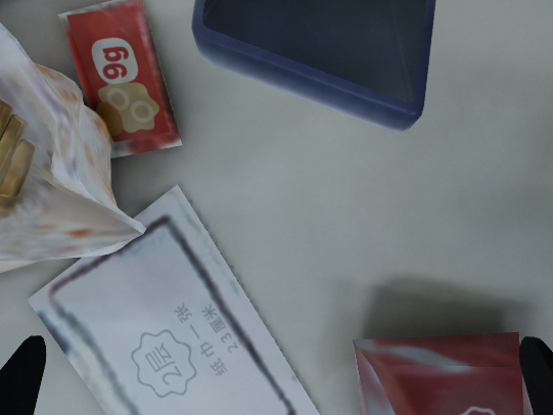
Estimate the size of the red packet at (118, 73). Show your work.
Actual span ≈ 8.5 cm
Edges: (99, 3), (140, 153)
Apparent span = √((140 - 99)² + (153 - 3)²) = 156 px
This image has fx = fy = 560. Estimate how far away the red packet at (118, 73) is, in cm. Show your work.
Depth = focal length × actual span / apparent span = 560 × 8.5 / 156 = 30.5 cm
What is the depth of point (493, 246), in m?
0.345
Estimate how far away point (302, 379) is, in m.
0.365
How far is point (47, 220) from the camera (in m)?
0.286
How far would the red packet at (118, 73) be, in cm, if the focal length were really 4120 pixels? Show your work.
Depth = focal length × actual span / apparent span = 4120 × 8.5 / 156 = 224.5 cm
